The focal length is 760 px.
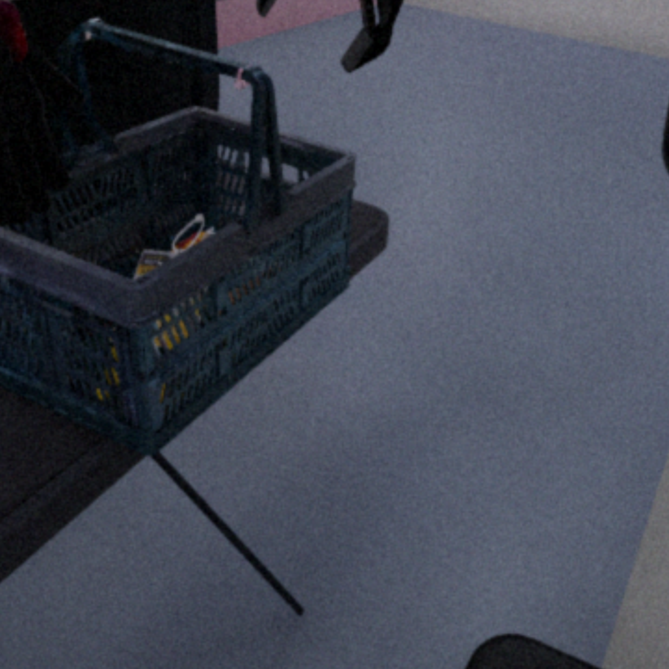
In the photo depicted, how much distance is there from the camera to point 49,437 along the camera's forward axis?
61.8cm

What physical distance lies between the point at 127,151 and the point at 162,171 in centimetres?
5.5

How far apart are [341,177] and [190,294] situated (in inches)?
8.41

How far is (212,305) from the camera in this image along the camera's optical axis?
0.606 meters

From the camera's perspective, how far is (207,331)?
613 mm

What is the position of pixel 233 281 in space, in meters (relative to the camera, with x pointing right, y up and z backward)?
(-0.078, 0.045, -0.619)

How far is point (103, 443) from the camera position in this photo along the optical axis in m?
0.614

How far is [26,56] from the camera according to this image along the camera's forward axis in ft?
1.875

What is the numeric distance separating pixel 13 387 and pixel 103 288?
17.8 cm

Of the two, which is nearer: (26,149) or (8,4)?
(8,4)

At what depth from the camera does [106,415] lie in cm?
61.7

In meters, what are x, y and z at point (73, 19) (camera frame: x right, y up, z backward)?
(-0.266, 0.326, -0.791)

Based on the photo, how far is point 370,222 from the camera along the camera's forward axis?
3.047 ft

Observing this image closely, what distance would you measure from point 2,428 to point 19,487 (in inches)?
2.67

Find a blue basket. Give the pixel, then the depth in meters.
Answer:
(147, 300), 0.529 meters

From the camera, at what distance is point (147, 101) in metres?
0.915
